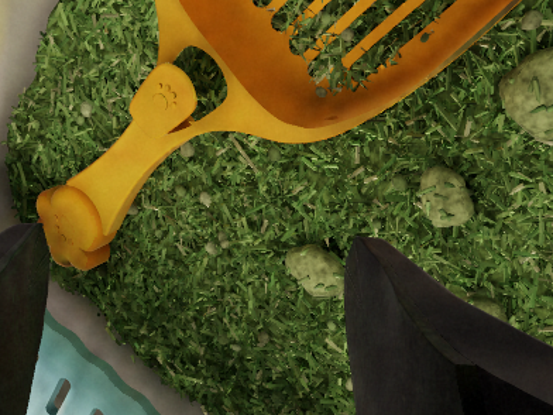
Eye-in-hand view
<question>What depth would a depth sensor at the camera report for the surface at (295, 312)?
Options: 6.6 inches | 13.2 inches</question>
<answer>13.2 inches</answer>
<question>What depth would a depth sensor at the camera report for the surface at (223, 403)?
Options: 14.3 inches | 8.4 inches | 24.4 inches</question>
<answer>14.3 inches</answer>
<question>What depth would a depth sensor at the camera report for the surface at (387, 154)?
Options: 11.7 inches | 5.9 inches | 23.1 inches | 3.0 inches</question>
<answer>11.7 inches</answer>
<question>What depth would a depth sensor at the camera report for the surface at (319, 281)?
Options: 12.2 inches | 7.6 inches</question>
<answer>12.2 inches</answer>
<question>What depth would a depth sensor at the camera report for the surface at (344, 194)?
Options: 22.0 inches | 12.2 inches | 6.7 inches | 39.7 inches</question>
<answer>12.2 inches</answer>
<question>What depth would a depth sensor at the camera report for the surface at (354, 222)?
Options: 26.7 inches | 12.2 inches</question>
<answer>12.2 inches</answer>
